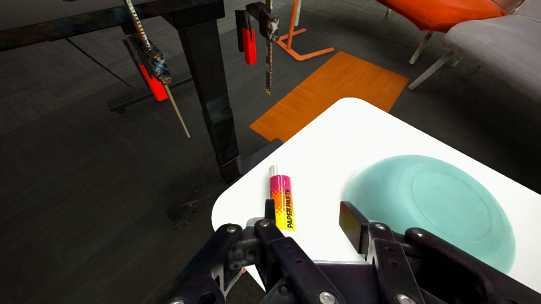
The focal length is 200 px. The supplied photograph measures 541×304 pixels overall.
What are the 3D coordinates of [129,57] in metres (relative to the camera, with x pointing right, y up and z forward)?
(-1.107, 0.746, 1.536)

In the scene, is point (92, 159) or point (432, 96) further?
point (432, 96)

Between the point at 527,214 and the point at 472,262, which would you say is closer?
the point at 472,262

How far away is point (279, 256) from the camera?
8.2 cm

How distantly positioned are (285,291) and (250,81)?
4.838ft

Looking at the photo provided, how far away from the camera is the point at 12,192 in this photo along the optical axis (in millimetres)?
883

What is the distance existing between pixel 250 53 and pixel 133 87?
127.6cm

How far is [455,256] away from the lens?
0.296 feet

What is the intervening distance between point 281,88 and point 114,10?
1231 millimetres

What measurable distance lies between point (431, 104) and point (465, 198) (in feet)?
5.025

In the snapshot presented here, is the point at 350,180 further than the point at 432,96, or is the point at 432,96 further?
the point at 432,96

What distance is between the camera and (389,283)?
0.228 ft

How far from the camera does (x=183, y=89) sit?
134.3 cm

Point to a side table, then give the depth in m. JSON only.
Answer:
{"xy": [287, 49], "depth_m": 1.689}

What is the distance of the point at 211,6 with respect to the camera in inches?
13.36

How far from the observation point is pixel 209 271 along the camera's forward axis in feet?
0.256

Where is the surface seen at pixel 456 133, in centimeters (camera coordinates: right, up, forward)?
(116.1, 11.7, 121.7)

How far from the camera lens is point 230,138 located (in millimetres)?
651
